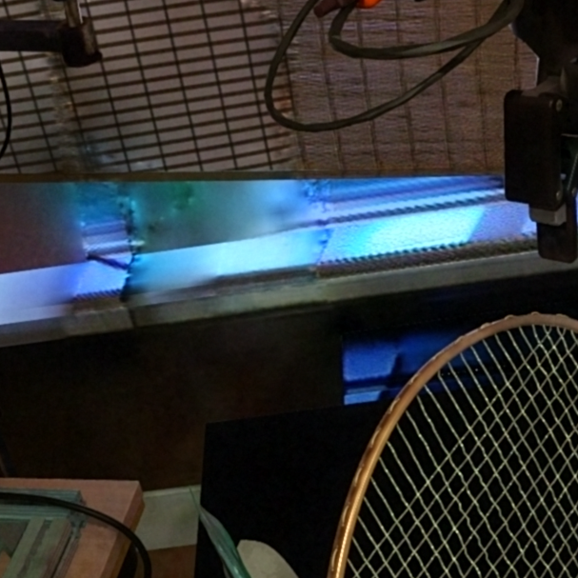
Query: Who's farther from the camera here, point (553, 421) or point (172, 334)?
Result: From the camera's viewpoint, the farther of point (553, 421) and point (172, 334) is point (172, 334).
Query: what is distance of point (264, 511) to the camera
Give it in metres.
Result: Point (264, 511) lies at roughly 1.3 metres from the camera.
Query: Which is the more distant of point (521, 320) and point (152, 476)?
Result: Looking at point (521, 320) and point (152, 476), the one further back is point (152, 476).
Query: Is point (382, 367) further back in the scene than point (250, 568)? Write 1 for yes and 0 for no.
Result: 1
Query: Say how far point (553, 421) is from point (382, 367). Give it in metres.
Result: Point (382, 367) lies at a distance from point (553, 421) of about 0.6 metres.
